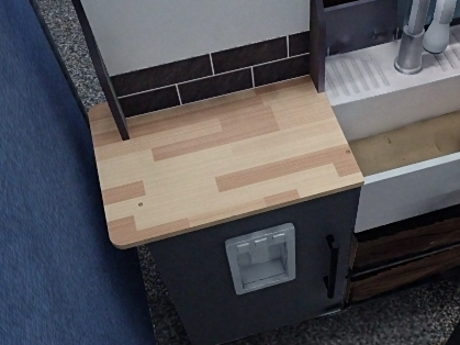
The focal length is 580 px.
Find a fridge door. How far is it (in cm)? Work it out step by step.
Position in the image: (249, 281)
Endpoints: (170, 296), (348, 249)
Size in the image = √((348 - 170)² + (296 - 249)²) = 184 px
Physical size ≈ 33.7 cm
Depth = focal length · physical size / size in the image = 580 · 33.7 / 184 = 106.2 cm
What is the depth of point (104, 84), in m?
0.85
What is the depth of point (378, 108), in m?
1.02
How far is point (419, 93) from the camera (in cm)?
101.8
